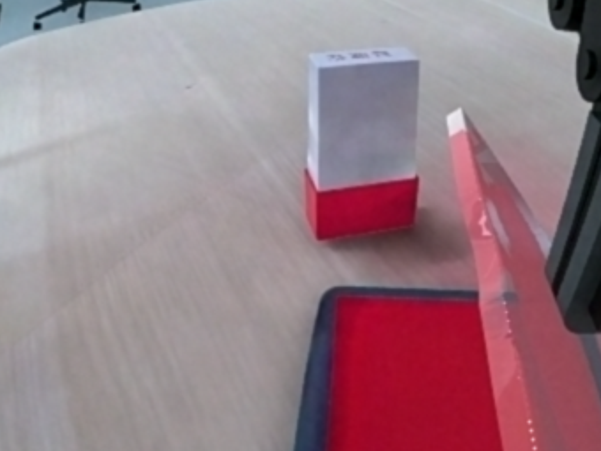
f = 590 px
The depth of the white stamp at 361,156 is 0.20 metres.
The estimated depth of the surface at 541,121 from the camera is 0.29 metres.
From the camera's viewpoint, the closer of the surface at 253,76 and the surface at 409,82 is the surface at 409,82.
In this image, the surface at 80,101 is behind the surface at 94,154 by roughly 0.05 metres.
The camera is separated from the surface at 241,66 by 0.35 metres.
